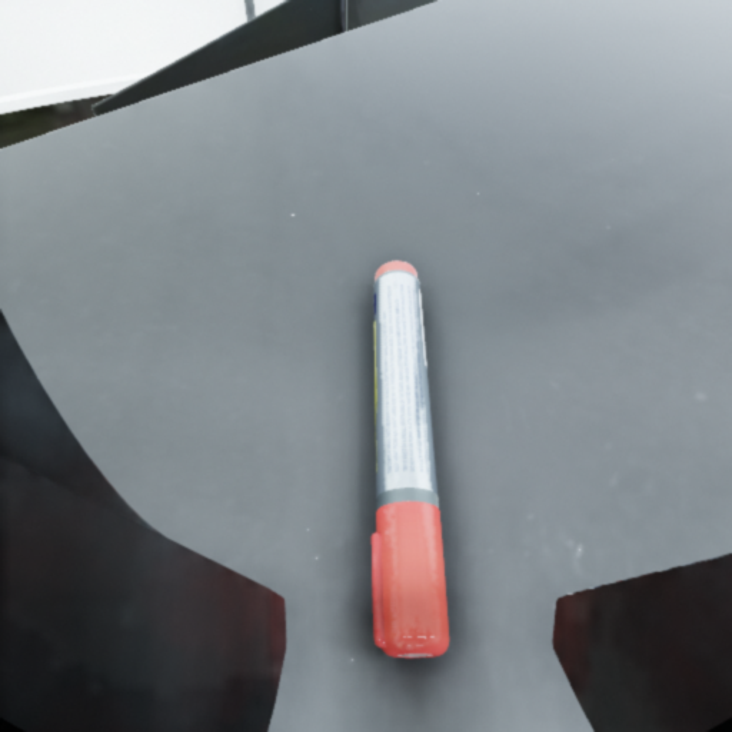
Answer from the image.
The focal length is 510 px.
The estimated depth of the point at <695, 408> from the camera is 0.177 metres.
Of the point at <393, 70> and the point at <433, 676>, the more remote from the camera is the point at <393, 70>.
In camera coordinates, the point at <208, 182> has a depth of 0.239 metres.
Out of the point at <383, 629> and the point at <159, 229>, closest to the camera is the point at <383, 629>.
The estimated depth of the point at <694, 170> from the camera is 0.258 metres.
